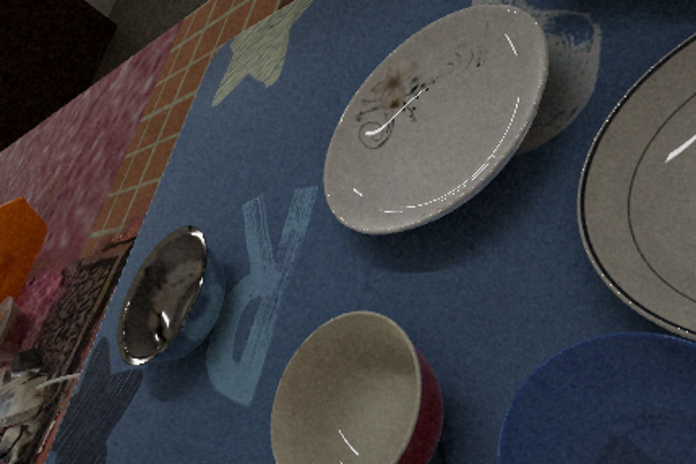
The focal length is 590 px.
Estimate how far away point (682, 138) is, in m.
0.28
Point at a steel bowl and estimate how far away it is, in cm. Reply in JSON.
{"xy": [192, 276], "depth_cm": 60.4}
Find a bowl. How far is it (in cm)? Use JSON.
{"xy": [356, 386], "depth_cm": 36.7}
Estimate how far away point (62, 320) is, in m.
1.09
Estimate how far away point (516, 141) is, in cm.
32.6
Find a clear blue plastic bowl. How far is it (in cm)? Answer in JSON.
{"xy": [592, 456], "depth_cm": 25.9}
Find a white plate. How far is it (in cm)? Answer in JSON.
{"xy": [471, 81], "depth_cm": 41.1}
